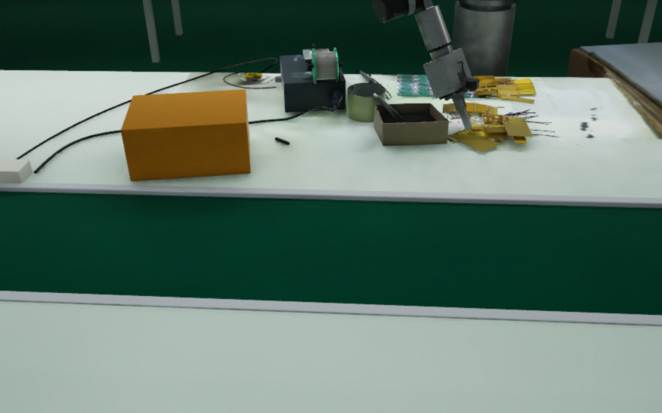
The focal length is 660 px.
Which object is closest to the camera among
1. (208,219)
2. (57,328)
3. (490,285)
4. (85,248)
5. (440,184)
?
(57,328)

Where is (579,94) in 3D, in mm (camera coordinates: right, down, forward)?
(601, -271, 1605)

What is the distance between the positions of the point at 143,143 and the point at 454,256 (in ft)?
1.980

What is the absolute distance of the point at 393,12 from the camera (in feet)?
4.324

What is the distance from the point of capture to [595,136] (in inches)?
55.57

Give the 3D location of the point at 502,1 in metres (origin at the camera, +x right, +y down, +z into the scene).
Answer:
(0.438, -0.524, 1.689)

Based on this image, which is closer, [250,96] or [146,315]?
[146,315]

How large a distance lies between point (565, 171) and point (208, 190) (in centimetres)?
68.6

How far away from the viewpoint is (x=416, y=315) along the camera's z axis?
931 mm

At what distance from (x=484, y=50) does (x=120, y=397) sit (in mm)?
1328

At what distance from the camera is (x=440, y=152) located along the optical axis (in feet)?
4.453

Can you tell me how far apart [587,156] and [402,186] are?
39.8cm

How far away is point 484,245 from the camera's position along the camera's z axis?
108.7 cm

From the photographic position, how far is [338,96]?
1491 mm

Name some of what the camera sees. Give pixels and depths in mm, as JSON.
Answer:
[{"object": "orange carton", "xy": [170, 151], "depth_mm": 1240}, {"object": "cardboard box", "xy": [419, 131], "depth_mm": 1366}, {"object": "green solder wire spool", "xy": [321, 72], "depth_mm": 1455}, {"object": "yellow strip", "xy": [496, 126], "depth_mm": 1416}]

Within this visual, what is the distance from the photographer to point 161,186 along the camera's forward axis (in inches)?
48.85

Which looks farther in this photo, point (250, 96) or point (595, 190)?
point (250, 96)

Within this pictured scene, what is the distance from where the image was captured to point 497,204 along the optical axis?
119.3cm
